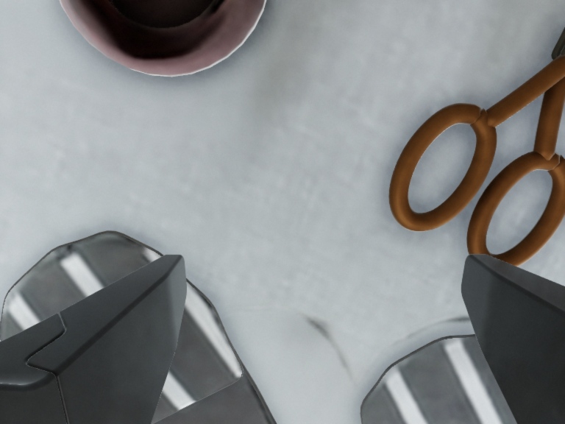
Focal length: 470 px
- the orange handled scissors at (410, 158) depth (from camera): 5.4 inches
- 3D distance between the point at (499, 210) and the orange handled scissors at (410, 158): 1.5 inches
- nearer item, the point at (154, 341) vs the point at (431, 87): The point at (154, 341)
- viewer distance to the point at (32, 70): 5.2 inches
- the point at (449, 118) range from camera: 5.3 inches
